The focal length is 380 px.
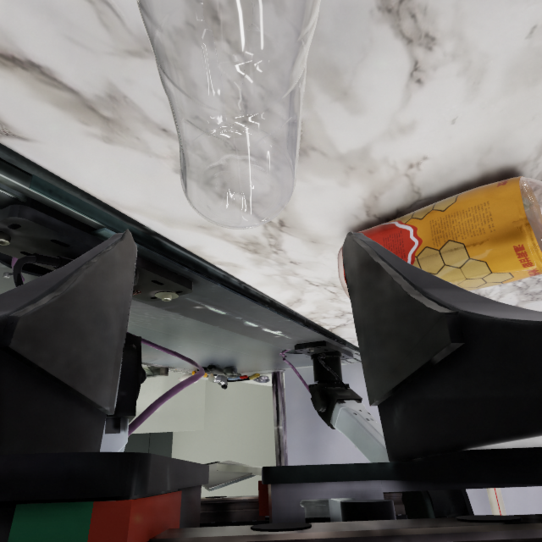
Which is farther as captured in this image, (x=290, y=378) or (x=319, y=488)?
(x=290, y=378)

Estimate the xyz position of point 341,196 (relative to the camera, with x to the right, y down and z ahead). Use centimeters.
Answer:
(5.3, -5.6, 28.9)

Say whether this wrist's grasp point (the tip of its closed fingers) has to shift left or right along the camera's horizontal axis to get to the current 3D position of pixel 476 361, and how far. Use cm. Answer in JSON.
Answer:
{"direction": "right", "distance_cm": 4.8}

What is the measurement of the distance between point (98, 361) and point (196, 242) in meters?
0.249

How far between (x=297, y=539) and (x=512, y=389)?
4.6 cm

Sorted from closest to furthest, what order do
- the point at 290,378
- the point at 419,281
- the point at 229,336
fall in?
the point at 419,281, the point at 229,336, the point at 290,378

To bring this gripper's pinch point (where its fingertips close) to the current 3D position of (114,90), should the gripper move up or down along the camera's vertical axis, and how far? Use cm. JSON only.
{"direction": "up", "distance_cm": 7.5}

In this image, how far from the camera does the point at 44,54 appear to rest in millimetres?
172

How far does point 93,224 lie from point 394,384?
294 mm

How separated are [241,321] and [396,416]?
517 mm

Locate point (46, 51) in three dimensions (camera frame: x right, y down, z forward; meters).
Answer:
(-0.100, -0.098, 0.171)

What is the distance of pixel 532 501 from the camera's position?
85.9cm

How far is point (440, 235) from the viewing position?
0.888 feet

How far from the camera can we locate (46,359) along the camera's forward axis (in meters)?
0.083

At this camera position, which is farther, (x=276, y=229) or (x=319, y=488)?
(x=276, y=229)

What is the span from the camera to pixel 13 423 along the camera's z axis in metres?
0.076

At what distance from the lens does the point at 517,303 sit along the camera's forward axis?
578mm

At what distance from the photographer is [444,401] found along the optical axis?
8.2 centimetres

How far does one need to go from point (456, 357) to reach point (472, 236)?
0.208 meters

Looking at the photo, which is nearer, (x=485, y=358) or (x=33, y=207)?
(x=485, y=358)

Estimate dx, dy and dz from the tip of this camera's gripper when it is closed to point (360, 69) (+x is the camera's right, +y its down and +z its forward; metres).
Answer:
(0.054, -0.081, 0.042)

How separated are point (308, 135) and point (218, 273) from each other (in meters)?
0.267

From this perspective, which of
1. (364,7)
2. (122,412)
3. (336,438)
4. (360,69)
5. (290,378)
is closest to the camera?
(364,7)

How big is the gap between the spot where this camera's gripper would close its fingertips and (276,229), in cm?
19.4

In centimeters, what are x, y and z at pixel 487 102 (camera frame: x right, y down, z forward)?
(11.6, -9.0, 20.6)

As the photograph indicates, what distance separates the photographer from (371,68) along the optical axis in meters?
0.184

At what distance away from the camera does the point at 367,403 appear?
43.01 inches
